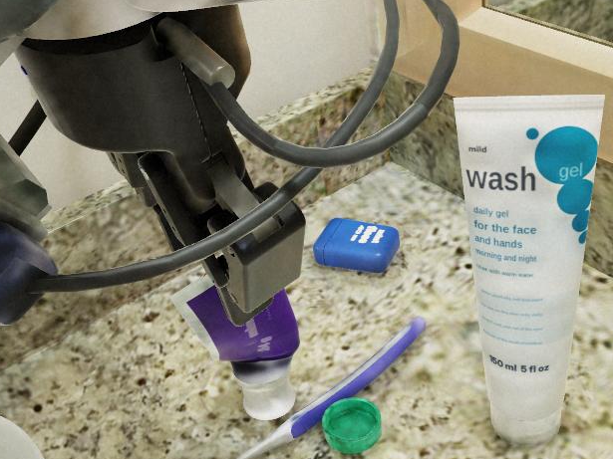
* **depth at the blue dental floss box at [371, 240]:** 59.4 cm
* **closer: point [244, 59] or point [9, 310]:** point [9, 310]
* **point [350, 447] behind point [47, 68] (depth):** 19.7 cm
* **distant one of point [185, 101], point [464, 109]:** point [464, 109]
* **true distance point [464, 109] to point [47, 68]:** 17.3 cm
* **point [70, 49] depth estimate:** 26.4 cm
